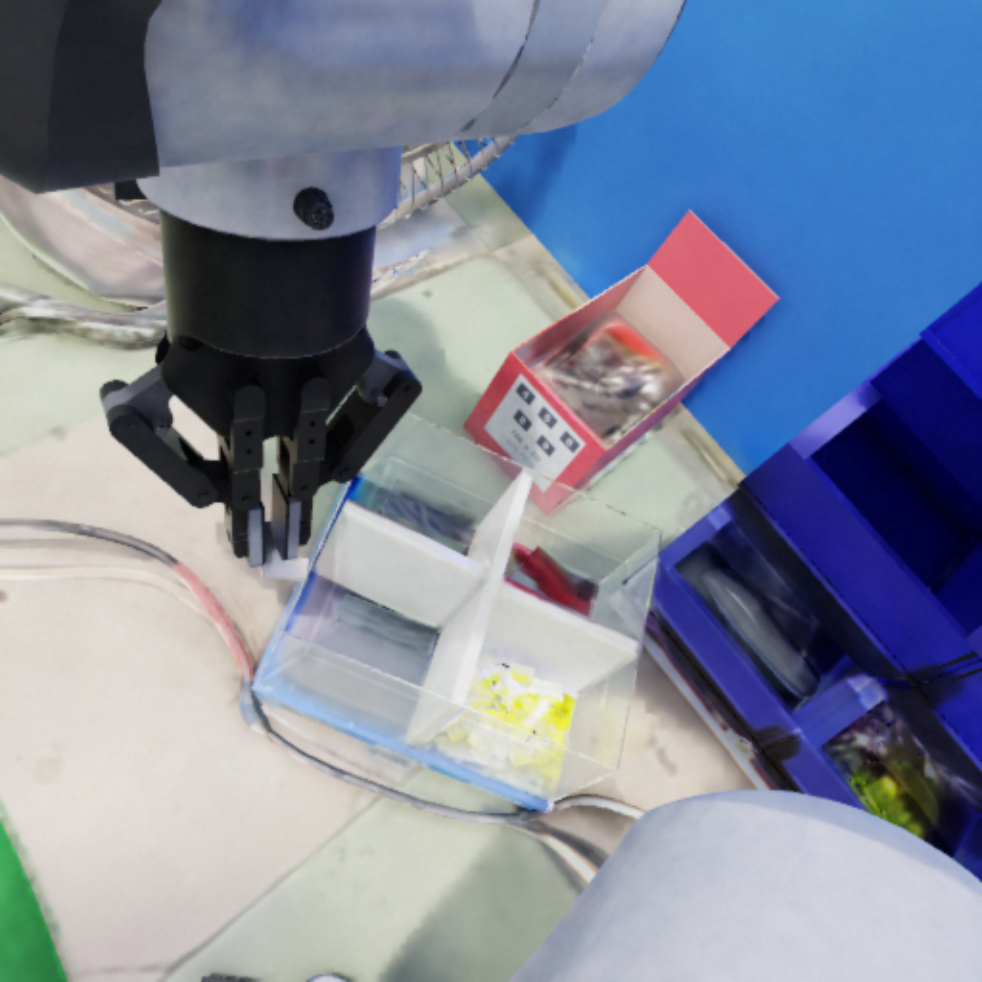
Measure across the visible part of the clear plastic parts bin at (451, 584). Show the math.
Physical size ≈ 20.2 cm
Edge pixels: (314, 547), (632, 692)
Size in the image = √((632 - 314)² + (692 - 547)²) = 349 px
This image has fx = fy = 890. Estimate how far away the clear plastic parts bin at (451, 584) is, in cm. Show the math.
Depth = focal length · physical size / size in the image = 890 · 20.2 / 349 = 51.5 cm
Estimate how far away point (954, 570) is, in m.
0.570
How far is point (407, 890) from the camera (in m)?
0.491
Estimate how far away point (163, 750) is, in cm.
48.1
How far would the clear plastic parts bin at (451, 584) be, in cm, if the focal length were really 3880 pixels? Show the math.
Depth = focal length · physical size / size in the image = 3880 · 20.2 / 349 = 224.6 cm
